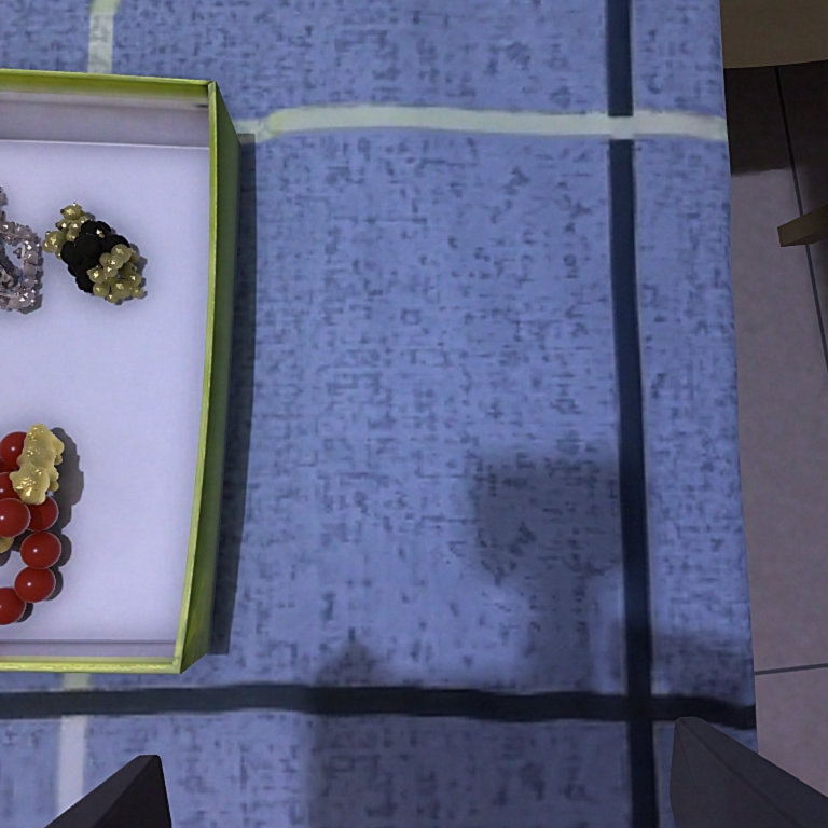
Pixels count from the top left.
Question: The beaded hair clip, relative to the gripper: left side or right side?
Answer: left

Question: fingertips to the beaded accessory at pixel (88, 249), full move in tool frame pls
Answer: left: 3.5 inches; up: 2.1 inches; forward: 5.6 inches

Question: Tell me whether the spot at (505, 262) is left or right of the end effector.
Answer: right

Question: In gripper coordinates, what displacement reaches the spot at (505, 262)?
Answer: right: 1.2 inches; up: 1.9 inches; forward: 6.0 inches

